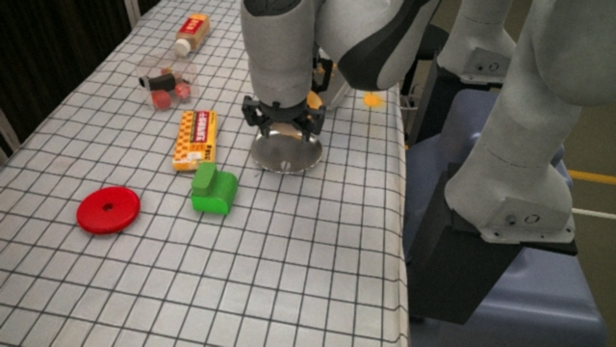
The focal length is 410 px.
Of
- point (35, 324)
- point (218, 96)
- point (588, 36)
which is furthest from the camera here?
point (218, 96)

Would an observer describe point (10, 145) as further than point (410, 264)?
Yes

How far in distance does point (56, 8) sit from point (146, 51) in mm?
571

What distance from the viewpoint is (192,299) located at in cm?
57.9

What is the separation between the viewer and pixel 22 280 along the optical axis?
584mm

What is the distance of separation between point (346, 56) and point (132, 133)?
530mm

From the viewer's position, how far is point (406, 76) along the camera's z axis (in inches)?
75.07

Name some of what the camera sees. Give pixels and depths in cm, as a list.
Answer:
- red round disc (100,216): 65.3 cm
- brown bottle (189,29): 105.4 cm
- clear plastic box (168,75): 83.7 cm
- green toy block (206,180): 66.4 cm
- yellow snack package (202,133): 79.6 cm

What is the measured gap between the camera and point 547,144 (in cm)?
57.5

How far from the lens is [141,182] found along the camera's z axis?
2.382 feet

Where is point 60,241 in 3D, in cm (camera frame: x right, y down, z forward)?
(-38.7, 10.6, 63.3)

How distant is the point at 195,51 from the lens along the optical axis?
3.491 feet

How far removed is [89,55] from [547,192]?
5.013ft

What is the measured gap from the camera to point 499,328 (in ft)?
3.184

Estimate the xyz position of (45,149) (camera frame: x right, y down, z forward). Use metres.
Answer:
(-0.496, -0.045, 0.766)

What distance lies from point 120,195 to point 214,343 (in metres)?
0.309

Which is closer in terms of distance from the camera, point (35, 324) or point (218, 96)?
point (35, 324)

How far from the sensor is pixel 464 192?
2.287ft
